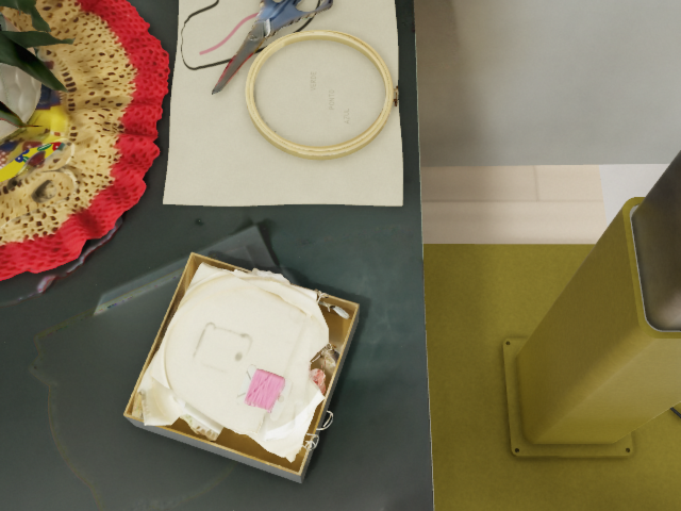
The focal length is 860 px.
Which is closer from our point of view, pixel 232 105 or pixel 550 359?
pixel 232 105

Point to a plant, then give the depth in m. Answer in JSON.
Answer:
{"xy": [17, 56], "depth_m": 0.783}

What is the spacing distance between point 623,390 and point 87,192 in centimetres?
61.1

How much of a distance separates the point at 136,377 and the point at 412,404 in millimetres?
255

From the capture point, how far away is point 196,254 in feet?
2.594

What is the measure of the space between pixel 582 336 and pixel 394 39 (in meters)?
0.387

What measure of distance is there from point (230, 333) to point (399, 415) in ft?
0.564

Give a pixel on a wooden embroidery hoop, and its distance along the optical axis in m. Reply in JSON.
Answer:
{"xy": [329, 154], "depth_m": 0.875}

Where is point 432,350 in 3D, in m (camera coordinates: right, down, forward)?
(0.140, 0.145, 1.314)

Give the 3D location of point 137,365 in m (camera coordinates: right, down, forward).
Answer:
(-0.188, 0.102, 0.800)

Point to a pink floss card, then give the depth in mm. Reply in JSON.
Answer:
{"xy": [258, 389], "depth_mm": 733}

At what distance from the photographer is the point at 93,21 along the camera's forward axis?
0.944m

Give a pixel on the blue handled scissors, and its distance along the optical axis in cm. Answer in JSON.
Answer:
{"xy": [286, 16], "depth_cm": 94.0}

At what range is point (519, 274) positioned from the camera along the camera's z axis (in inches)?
53.71

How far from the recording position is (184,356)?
74.5 cm

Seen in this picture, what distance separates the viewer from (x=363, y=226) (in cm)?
85.8

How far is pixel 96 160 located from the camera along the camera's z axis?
87.3 cm

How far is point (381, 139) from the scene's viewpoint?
2.931 ft

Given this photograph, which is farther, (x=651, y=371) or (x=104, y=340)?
(x=651, y=371)

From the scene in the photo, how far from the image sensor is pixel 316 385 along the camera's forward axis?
0.745 m

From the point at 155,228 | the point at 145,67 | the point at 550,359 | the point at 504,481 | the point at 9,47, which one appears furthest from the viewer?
the point at 504,481
